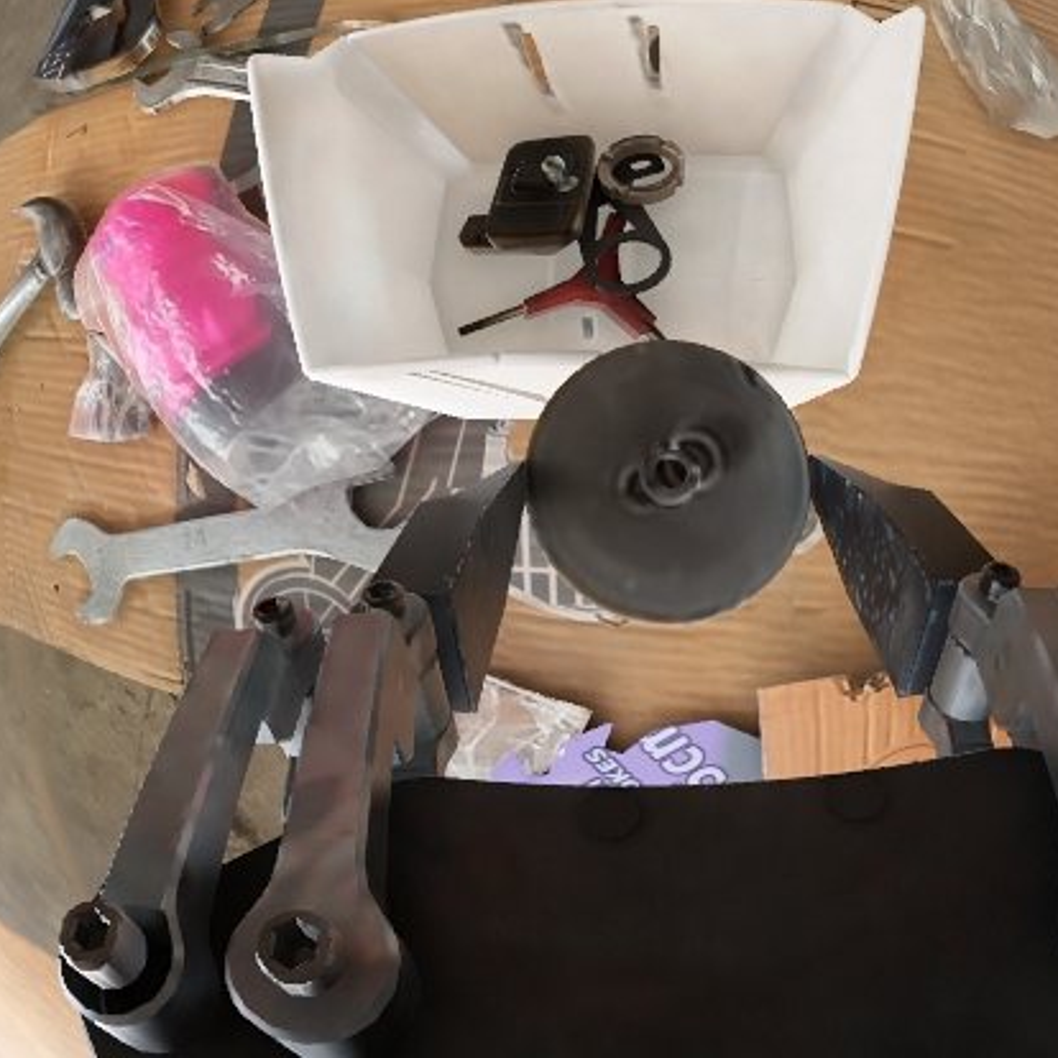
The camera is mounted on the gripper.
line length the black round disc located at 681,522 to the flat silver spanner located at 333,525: 23.0 centimetres.
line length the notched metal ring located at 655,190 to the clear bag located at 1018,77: 25.0 centimetres.
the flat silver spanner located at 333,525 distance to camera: 29.5 centimetres.
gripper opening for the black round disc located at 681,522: 5.9 centimetres.
